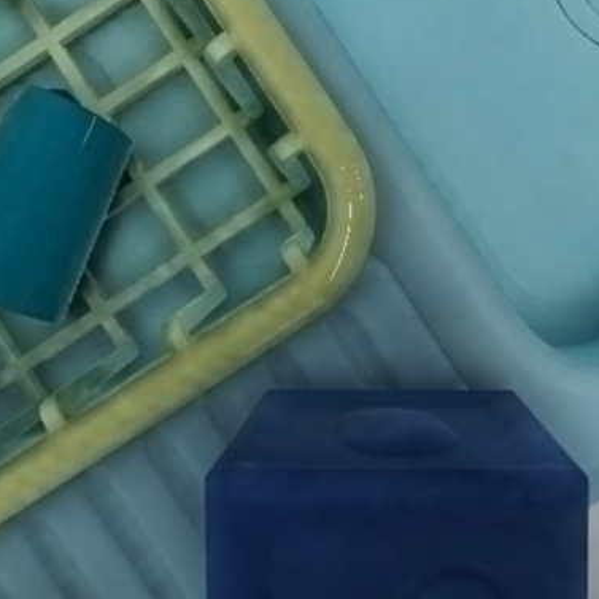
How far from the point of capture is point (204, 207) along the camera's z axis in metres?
0.21

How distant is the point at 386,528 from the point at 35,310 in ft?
0.39

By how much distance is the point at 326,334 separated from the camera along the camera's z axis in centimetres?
15.0

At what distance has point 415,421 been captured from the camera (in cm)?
12.3

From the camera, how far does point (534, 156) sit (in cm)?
20.0

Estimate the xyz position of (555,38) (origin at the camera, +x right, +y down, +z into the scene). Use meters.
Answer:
(0.076, -0.078, 0.198)

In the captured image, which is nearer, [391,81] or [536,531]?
[536,531]

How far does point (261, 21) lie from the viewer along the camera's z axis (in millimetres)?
141

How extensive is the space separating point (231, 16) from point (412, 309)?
71 mm

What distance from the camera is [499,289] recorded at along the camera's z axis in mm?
149

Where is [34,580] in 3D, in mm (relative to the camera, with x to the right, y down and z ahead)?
(-56, 60, 162)

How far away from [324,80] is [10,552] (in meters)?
0.12

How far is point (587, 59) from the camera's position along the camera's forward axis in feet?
0.65

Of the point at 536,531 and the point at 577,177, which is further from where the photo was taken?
the point at 577,177

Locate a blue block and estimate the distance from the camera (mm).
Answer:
(348, 504), 98 mm

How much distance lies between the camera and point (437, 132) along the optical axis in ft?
0.66

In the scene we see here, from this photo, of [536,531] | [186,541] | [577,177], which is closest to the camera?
[536,531]

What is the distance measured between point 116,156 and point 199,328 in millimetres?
55
